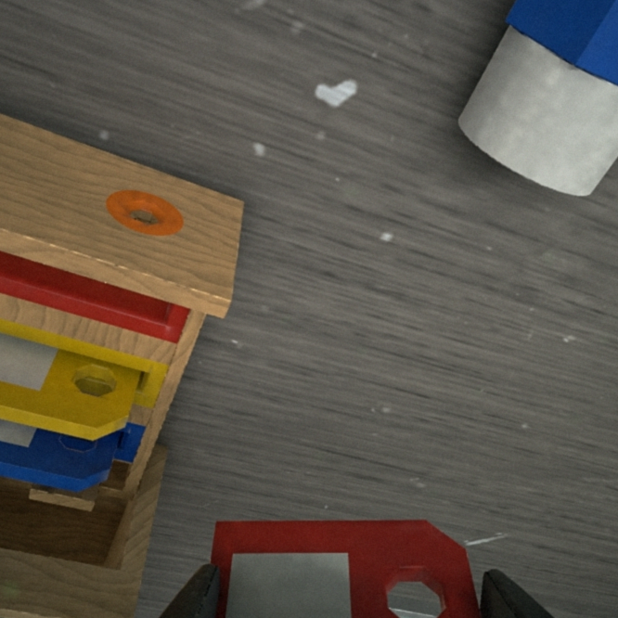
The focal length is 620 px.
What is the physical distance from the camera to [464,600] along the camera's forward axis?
0.129 metres

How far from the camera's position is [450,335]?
9.11 inches

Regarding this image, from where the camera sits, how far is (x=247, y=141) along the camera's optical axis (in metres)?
0.184

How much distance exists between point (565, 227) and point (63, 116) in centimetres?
15.9

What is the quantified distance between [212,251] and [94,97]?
59mm

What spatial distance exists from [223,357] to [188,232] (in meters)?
0.082

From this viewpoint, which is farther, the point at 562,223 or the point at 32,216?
the point at 562,223

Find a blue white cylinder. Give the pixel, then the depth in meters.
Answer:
(518, 91), 0.145 meters

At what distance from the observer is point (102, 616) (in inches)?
8.00

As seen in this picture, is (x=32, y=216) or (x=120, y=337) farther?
(x=120, y=337)

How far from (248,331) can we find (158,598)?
0.203m

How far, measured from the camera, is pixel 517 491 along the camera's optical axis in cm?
29.1

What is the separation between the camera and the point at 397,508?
297 millimetres

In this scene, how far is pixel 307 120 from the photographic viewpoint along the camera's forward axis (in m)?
0.181

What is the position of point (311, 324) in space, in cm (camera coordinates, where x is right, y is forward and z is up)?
(0.1, 22.7, -0.6)

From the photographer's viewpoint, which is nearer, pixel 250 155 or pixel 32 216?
pixel 32 216

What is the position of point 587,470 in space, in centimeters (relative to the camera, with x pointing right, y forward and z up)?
(12.9, 28.3, -7.5)

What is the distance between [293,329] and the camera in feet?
0.749
